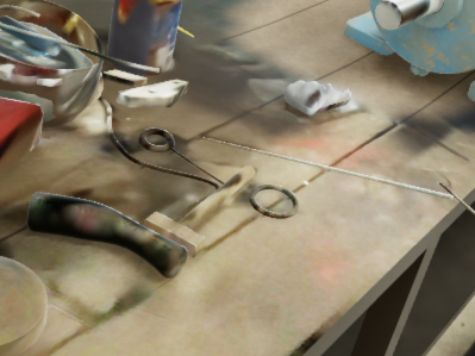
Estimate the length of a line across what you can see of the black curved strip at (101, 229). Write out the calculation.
Actual size ≈ 16.5 cm
Opposite edges: (29, 204), (186, 259)
Apparent size = √((186 − 29)² + (259 − 204)²) = 166 px
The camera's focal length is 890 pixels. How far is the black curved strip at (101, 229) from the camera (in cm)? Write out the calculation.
Depth = focal length × actual size ÷ apparent size = 890 × 16.5 ÷ 166 = 88.5 cm
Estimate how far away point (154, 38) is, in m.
1.210
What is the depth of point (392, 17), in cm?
124.2
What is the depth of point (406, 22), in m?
1.253
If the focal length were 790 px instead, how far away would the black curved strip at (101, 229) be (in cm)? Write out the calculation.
Depth = focal length × actual size ÷ apparent size = 790 × 16.5 ÷ 166 = 78.5 cm
